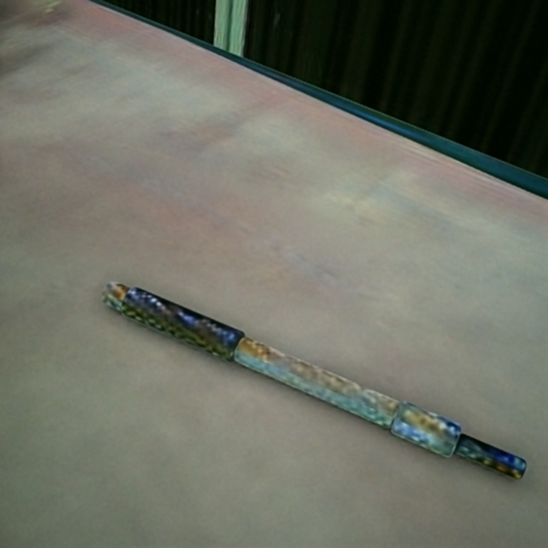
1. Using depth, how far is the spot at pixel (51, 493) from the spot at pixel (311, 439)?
72 mm.
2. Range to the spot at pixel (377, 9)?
641 mm.
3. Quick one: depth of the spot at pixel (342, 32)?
679 mm.
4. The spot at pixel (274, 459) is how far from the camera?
168 mm.
